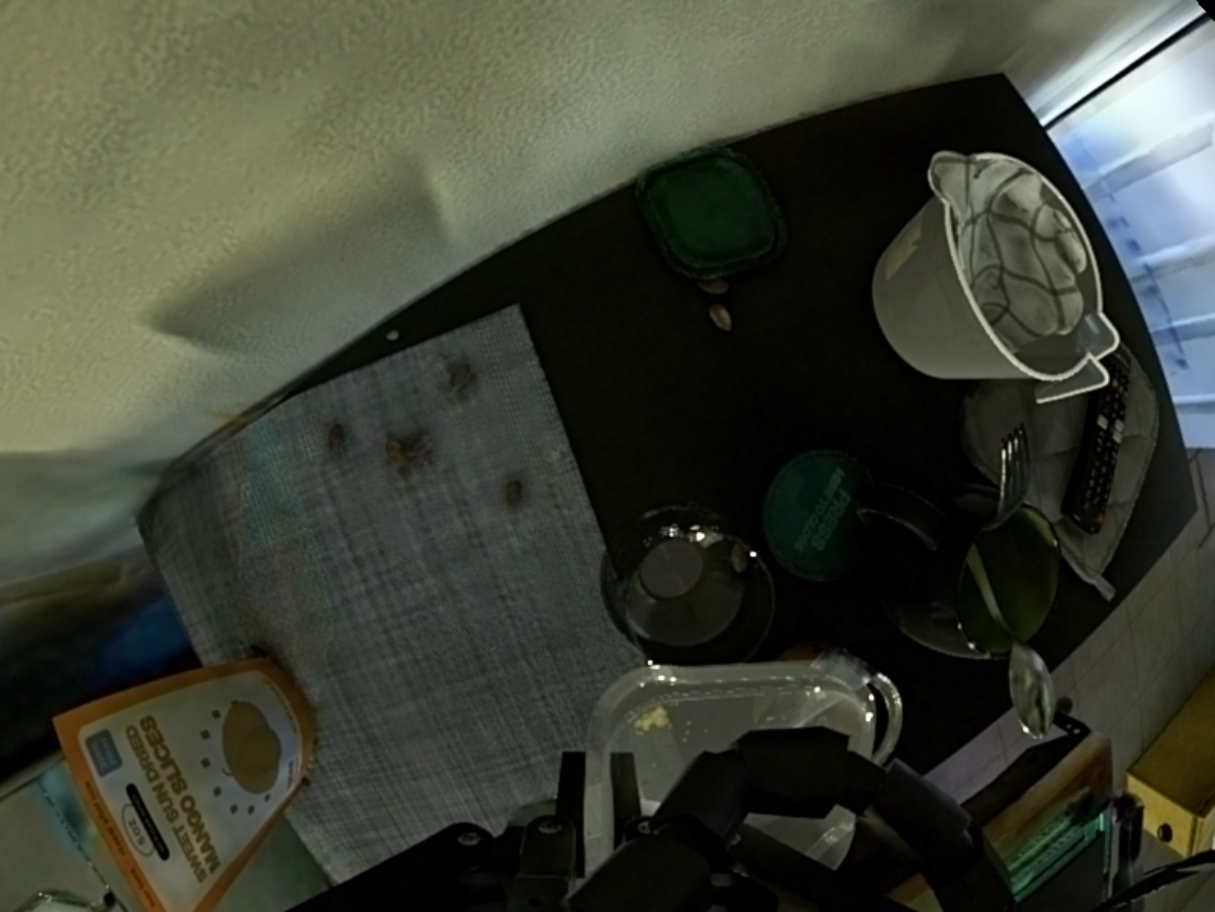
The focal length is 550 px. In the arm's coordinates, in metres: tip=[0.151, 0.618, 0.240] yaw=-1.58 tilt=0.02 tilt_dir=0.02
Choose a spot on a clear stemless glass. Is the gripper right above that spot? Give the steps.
Clear stemless glass: pixel (666, 581)
Spot straight below the gripper: (597, 623)
Gap right in the picture ≈ 0.044 m
Gap up in the picture ≈ 0.028 m
Picture right, in the arm's axes = (cos(yaw), sin(yaw)) = (cos(-1.58), sin(-1.58)) = (-0.009, -1.000)
Picture up, in the arm's axes = (-sin(yaw), cos(yaw)) = (1.000, -0.009)
Move = gap right × picture right + gap up × picture up = 0.044 × (-0.009, -1.000) + 0.028 × (1.000, -0.009) = (0.028, -0.044) m
New position = tip + move = (0.151, 0.618) + (0.028, -0.044) = (0.179, 0.574) m
Distance to move = √(0.028² + (-0.044)²) = 0.052 m
Lined up (within 0.02 m)? 0.052 ≥ 0.02, so no
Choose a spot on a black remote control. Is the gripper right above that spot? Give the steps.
Black remote control: pixel (1098, 444)
Spot straight below the gripper: (597, 623)
Gap right in the picture ≈ 0.388 m
Gap up in the picture ≈ 0.134 m
Picture right, in the arm's axes = (cos(yaw), sin(yaw)) = (cos(-1.58), sin(-1.58)) = (-0.009, -1.000)
Picture up, in the arm's axes = (-sin(yaw), cos(yaw)) = (1.000, -0.009)
Move = gap right × picture right + gap up × picture up = 0.388 × (-0.009, -1.000) + 0.134 × (1.000, -0.009) = (0.131, -0.389) m
New position = tip + move = (0.151, 0.618) + (0.131, -0.389) = (0.282, 0.229) m
Distance to move = √(0.131² + (-0.389)²) = 0.410 m
Lined up (within 0.02 m)? 0.410 ≥ 0.02, so no
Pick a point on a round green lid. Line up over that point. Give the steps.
Round green lid: pixel (816, 517)
Spot straight below the gripper: (597, 623)
Gap right in the picture ≈ 0.141 m
Gap up in the picture ≈ 0.069 m
Picture right, in the arm's axes = (cos(yaw), sin(yaw)) = (cos(-1.58), sin(-1.58)) = (-0.009, -1.000)
Picture up, in the arm's axes = (-sin(yaw), cos(yaw)) = (1.000, -0.009)
Move = gap right × picture right + gap up × picture up = 0.141 × (-0.009, -1.000) + 0.069 × (1.000, -0.009) = (0.068, -0.142) m
New position = tip + move = (0.151, 0.618) + (0.068, -0.142) = (0.219, 0.476) m
Distance to move = √(0.068² + (-0.142)²) = 0.157 m
Lined up before the move (within 0.02 m)? 0.157 ≥ 0.02, so no
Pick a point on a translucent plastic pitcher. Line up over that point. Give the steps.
Translucent plastic pitcher: pixel (958, 333)
Spot straight below the gripper: (597, 623)
Gap right in the picture ≈ 0.196 m
Gap up in the picture ≈ 0.178 m
Picture right, in the arm's axes = (cos(yaw), sin(yaw)) = (cos(-1.58), sin(-1.58)) = (-0.009, -1.000)
Picture up, in the arm's axes = (-sin(yaw), cos(yaw)) = (1.000, -0.009)
Move = gap right × picture right + gap up × picture up = 0.196 × (-0.009, -1.000) + 0.178 × (1.000, -0.009) = (0.176, -0.198) m
New position = tip + move = (0.151, 0.618) + (0.176, -0.198) = (0.327, 0.420) m
Distance to move = √(0.176² + (-0.198)²) = 0.265 m
Lined up before the move (within 0.02 m)? 0.265 ≥ 0.02, so no
